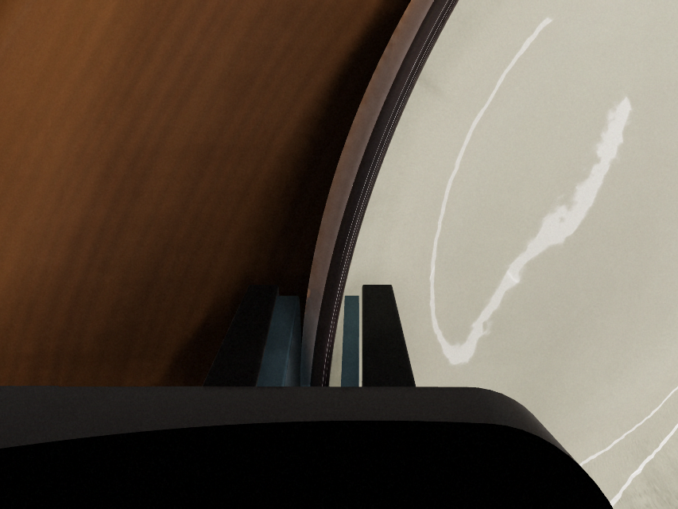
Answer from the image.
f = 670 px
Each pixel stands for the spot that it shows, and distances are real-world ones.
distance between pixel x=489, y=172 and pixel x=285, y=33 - 1.6 in.
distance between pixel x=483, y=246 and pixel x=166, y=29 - 2.5 in.
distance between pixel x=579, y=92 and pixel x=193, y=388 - 4.4 in.
